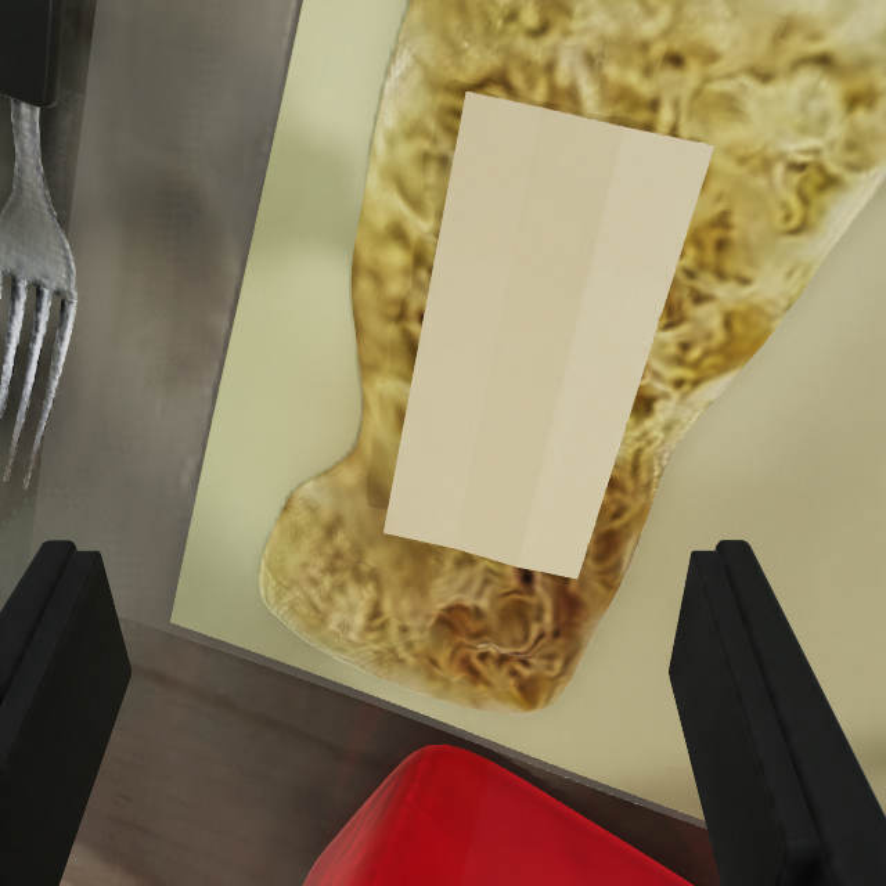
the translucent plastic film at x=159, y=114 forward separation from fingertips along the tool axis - 0.13 m
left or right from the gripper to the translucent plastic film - left
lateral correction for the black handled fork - left
